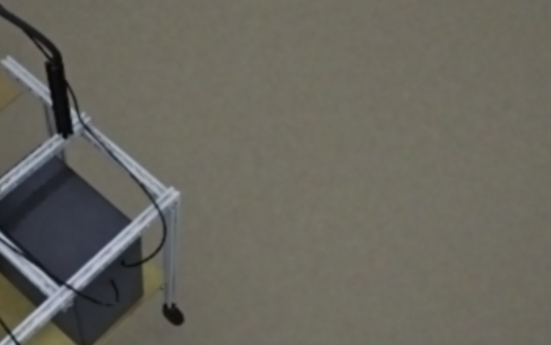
What is the direct line distance between point (44, 246) and point (123, 255) in feet? 0.4 ft
Estimate how far from the lens point (175, 205) is. Measure in feet. 5.0 ft
What depth does the camera see point (44, 246) at in feet? 5.0 ft
For this image, determine the depth of point (128, 242). Measure in feet. 4.8 ft
What's the range from the camera to point (7, 255) in feet? 4.7 ft
